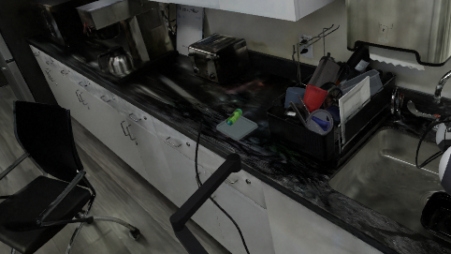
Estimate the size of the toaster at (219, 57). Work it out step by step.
Real size ≈ 32.5 cm
Endpoints: (193, 70), (246, 45)
Apparent size = √((246 − 193)² + (70 − 45)²) = 59 px
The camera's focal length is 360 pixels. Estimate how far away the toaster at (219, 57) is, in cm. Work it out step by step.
Depth = focal length × real size / apparent size = 360 × 32.5 / 59 = 198.3 cm
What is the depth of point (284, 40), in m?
1.750
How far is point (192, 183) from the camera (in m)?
1.843
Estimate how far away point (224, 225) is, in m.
1.777
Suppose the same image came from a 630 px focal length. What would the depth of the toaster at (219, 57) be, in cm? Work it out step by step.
Depth = focal length × real size / apparent size = 630 × 32.5 / 59 = 347.0 cm
